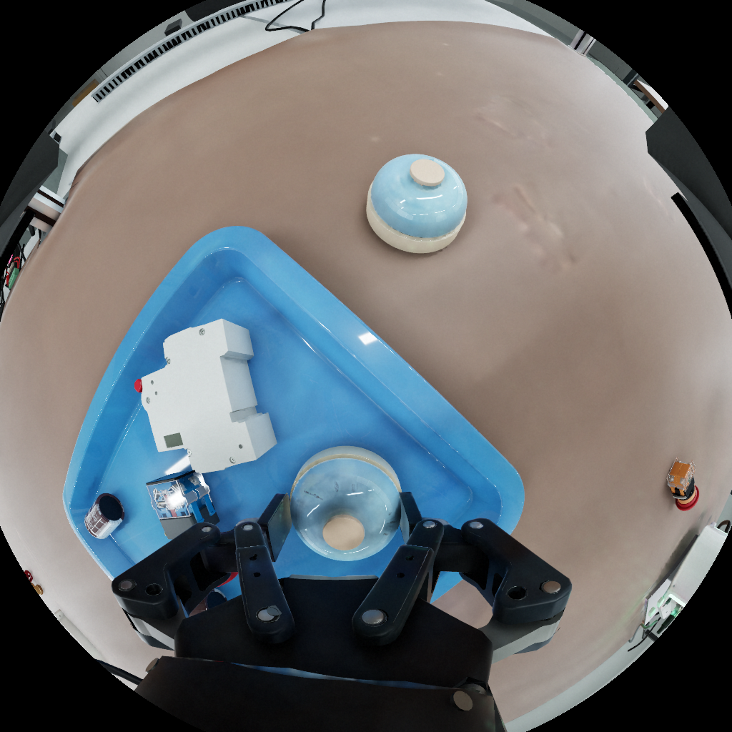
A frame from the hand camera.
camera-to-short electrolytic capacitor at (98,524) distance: 4.8 in.
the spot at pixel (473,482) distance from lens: 5.8 in.
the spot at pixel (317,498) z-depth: 4.7 in.
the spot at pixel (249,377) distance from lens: 6.1 in.
